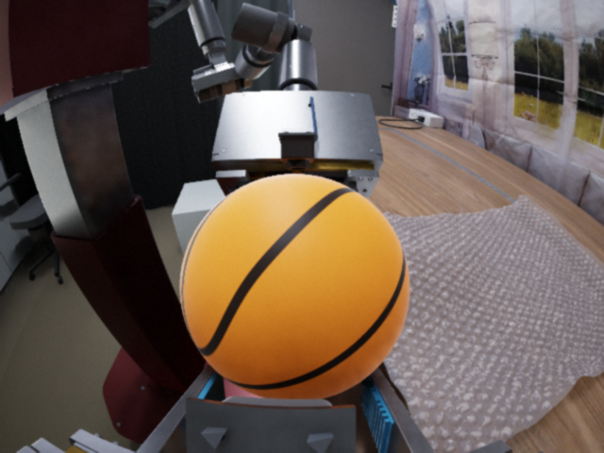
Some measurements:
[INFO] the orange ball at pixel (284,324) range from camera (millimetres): 82
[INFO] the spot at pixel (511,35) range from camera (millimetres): 423
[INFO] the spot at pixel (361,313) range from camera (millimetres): 87
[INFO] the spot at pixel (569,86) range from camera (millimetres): 345
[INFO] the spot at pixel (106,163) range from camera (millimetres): 310
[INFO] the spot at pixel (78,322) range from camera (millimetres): 1045
